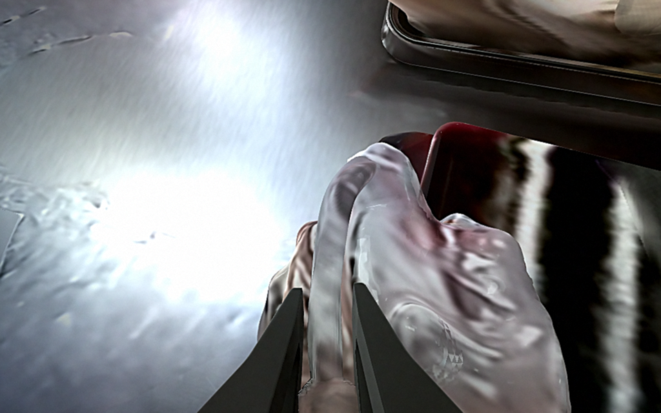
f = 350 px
please estimate depth for the spot at pixel (418, 373)
61 mm
Which one is deeper in the image, the spot at pixel (362, 67) or the spot at pixel (536, 351)?
the spot at pixel (362, 67)
Find the distance between the spot at pixel (223, 202) and the camera.
315 mm
Please tell me the depth of the spot at pixel (272, 148) as seen from the camera.
333 mm
